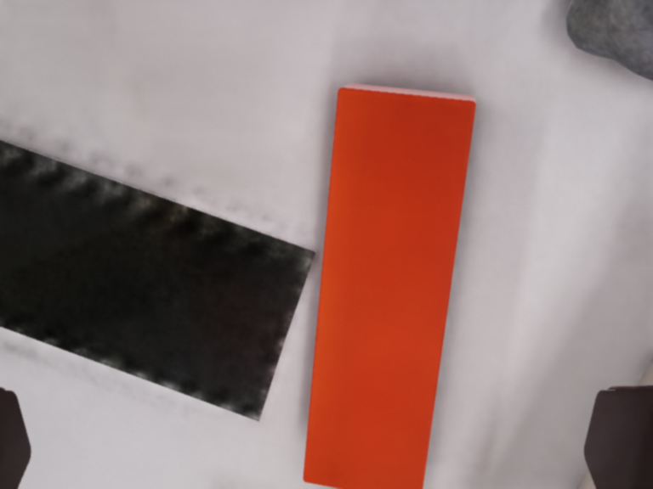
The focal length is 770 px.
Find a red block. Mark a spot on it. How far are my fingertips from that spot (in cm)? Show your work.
Where the fingertips would meet: at (307, 419), depth ~ 10.2 cm
Red block: at (389, 231), depth ~ 16.0 cm
Forward = object depth - fingertip depth = 16.0 - 10.2 = 5.8 cm
Right of the fingertips ~ 1.6 cm
Down from the fingertips ~ -2.6 cm
Distance = sqrt(forward**2 + right**2 + down**2) = sqrt(5.8**2 + 1.6**2 + (-2.6)**2) = 6.6 cm
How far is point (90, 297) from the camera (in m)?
0.194
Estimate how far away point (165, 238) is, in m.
0.186
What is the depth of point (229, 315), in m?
0.188
